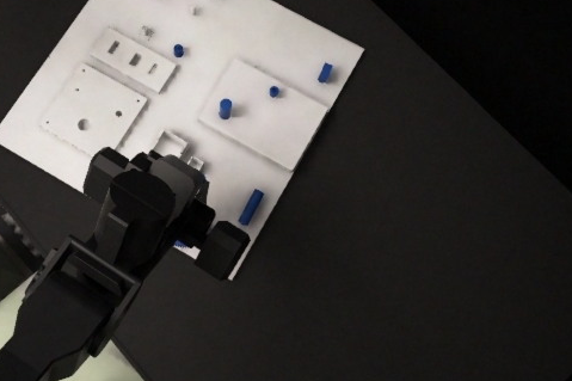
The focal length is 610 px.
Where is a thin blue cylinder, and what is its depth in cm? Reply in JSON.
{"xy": [245, 217], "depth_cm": 79.9}
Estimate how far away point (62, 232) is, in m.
0.81
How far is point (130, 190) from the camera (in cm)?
50.7
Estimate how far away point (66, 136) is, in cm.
83.1
